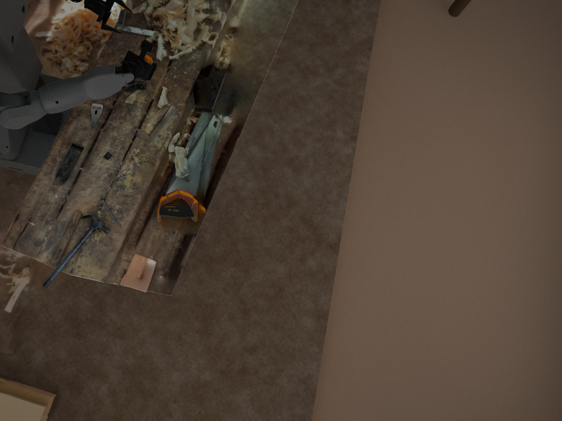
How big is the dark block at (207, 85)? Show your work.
Physical size: about 21.0 cm
Opposite edges: (198, 111), (215, 66)
Size in pixels = sqrt((215 - 198)^2 + (111 - 66)^2) = 48 px
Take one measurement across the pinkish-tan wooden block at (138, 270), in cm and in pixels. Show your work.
Physical size: about 12.8 cm
Opposite edges: (133, 288), (144, 256)
Size in pixels = sqrt((144 - 133)^2 + (288 - 256)^2) = 34 px
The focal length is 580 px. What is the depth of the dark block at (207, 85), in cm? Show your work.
Depth = focal length * physical size / size in pixels = 580 * 21.0 / 48 = 253.8 cm
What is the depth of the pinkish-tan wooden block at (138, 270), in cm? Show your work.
Depth = focal length * physical size / size in pixels = 580 * 12.8 / 34 = 218.4 cm
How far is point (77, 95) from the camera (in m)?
2.01
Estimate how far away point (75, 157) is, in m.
2.30
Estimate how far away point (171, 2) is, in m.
2.45
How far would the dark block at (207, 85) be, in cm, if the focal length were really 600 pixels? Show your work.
Depth = focal length * physical size / size in pixels = 600 * 21.0 / 48 = 262.5 cm
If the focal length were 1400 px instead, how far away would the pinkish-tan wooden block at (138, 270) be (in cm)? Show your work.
Depth = focal length * physical size / size in pixels = 1400 * 12.8 / 34 = 527.1 cm
